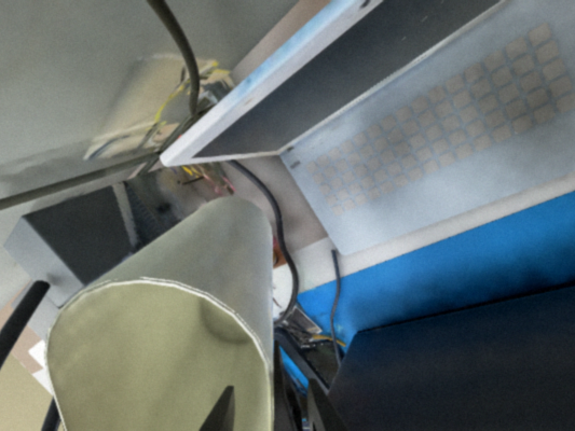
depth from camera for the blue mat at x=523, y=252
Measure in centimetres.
Roughly 37.6 centimetres.

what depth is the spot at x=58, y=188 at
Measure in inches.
Its depth is about 10.5 inches.

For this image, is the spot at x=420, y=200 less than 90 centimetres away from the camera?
yes

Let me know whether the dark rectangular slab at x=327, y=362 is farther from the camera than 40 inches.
no

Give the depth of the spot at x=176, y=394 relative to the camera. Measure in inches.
Estimated at 7.4 inches.

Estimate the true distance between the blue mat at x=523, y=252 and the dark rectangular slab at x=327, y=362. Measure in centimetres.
I'd say 38.2 centimetres.

